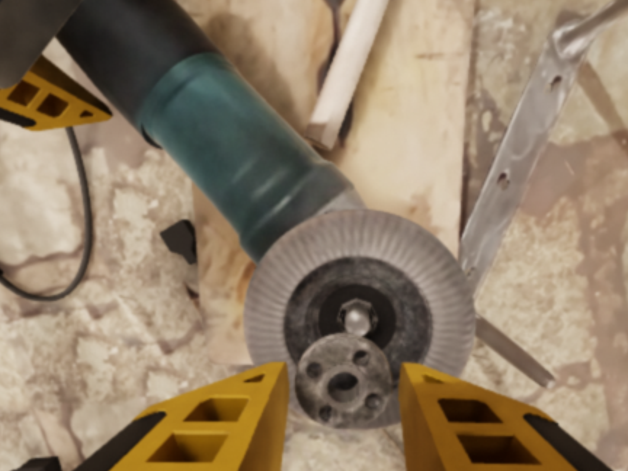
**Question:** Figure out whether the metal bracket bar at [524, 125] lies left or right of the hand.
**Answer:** Right, judging by the image.

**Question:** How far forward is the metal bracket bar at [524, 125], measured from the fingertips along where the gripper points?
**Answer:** Close to 11.3 inches.

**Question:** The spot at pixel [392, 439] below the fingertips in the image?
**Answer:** Yes.

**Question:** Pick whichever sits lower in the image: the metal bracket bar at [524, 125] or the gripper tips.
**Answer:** The gripper tips are lower in the image.

